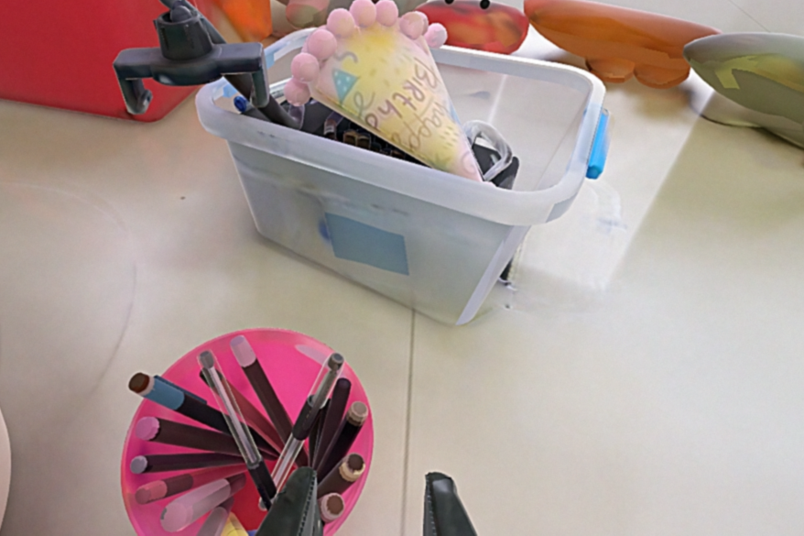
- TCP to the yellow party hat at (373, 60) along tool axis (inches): 12.7
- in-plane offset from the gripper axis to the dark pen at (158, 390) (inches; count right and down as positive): [-4.2, 2.9]
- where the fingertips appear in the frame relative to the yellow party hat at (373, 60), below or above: below
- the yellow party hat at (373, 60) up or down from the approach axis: up
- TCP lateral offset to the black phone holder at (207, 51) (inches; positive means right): -3.8
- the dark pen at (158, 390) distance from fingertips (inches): 6.4
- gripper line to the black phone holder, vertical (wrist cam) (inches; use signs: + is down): -2.8
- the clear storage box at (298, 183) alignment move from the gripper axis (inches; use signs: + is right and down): [-2.9, 1.4]
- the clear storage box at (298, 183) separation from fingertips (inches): 12.3
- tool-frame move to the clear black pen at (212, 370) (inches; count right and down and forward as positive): [-3.5, 3.1, 4.7]
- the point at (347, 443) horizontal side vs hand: left
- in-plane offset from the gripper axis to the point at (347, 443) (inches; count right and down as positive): [-0.6, 4.1]
